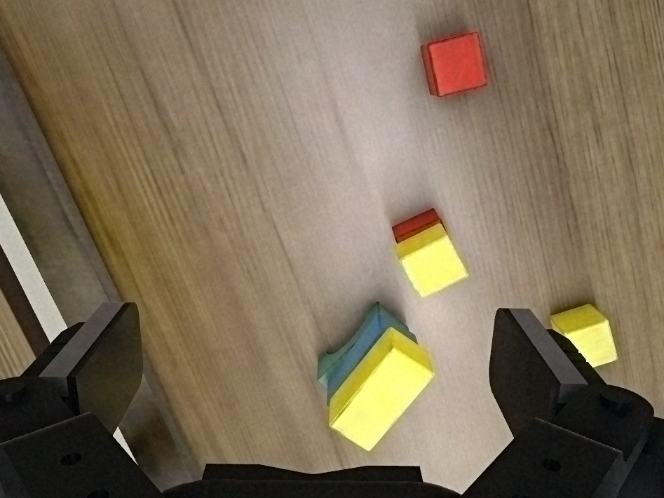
How far back from the lens is the yellow bar at (381,375)? Tell me briefly. Around 332mm.
Depth order question: does the yellow cube at (421,260) come after the spot at pixel (118,295) going away from the camera? Write 1 for yes and 0 for no. 0
Estimate the distance between the camera and the red cube at (458,54). Tell me briefly. Roughly 339mm.
Estimate the camera's range to the blue bar at (376,333). Tell me briefly. Roughly 362mm.
Is the spot at pixel (307,257) or is the spot at pixel (113,374) the farther one from the camera? Tell me briefly. Looks like the spot at pixel (307,257).
Depth of the spot at pixel (305,305) from the viewer? Tell me briefly. It's 416mm away.
